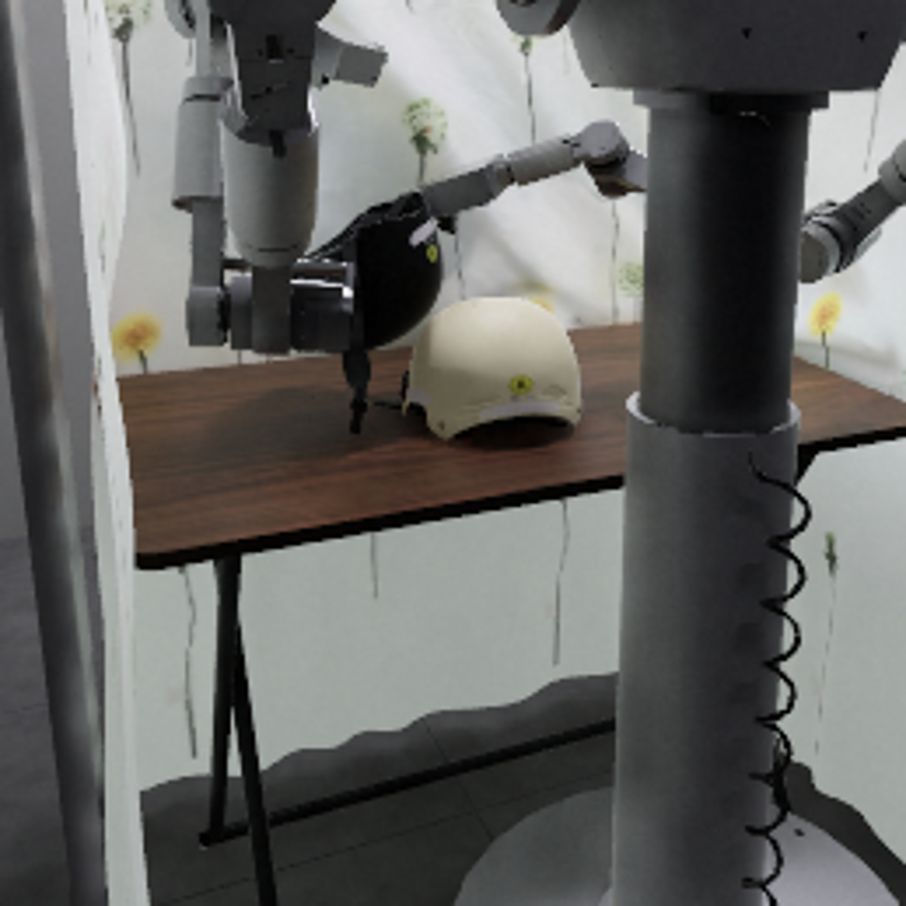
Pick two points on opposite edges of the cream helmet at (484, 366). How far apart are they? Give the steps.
True size ≈ 21.7 cm
Edge pixels: (402, 377), (573, 355)
Size in the image = sqrt((573 - 402)^2 + (377 - 355)^2) = 172 px
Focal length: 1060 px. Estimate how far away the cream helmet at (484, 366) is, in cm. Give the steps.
Depth = focal length * true size / size in the image = 1060 * 21.7 / 172 = 133.7 cm
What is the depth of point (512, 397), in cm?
125.8
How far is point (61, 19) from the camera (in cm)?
243.8
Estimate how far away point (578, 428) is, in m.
1.334
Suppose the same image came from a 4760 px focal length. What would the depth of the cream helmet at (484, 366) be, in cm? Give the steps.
Depth = focal length * true size / size in the image = 4760 * 21.7 / 172 = 600.5 cm
